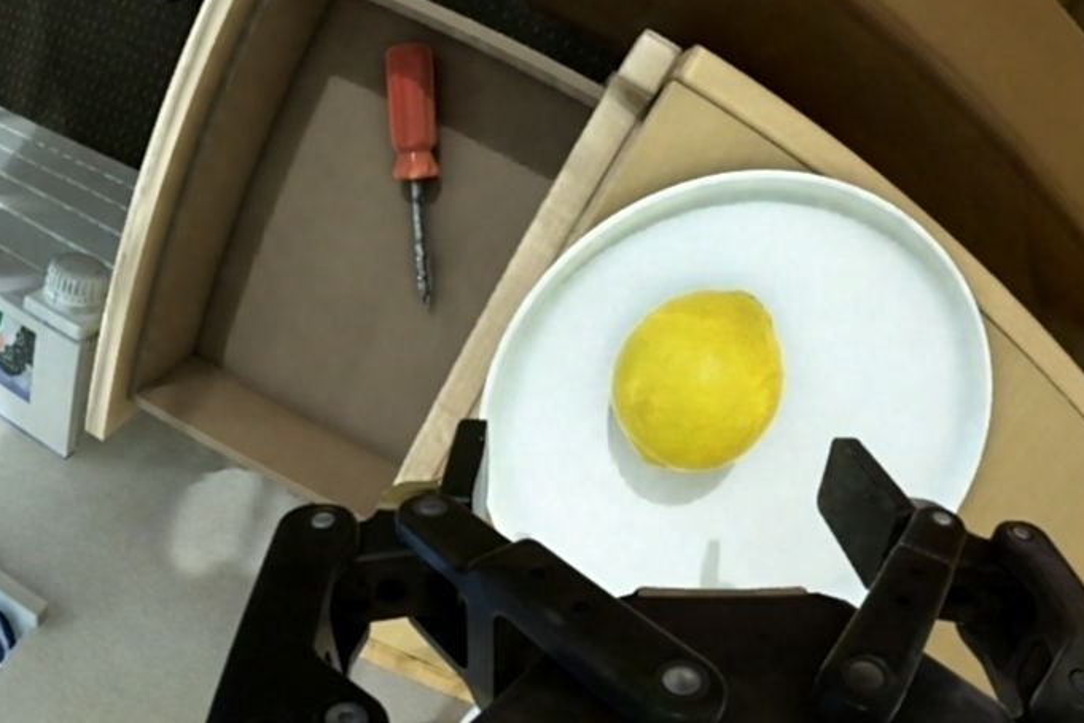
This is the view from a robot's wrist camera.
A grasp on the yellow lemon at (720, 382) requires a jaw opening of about 68 mm.
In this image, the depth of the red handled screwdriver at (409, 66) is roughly 370 mm.
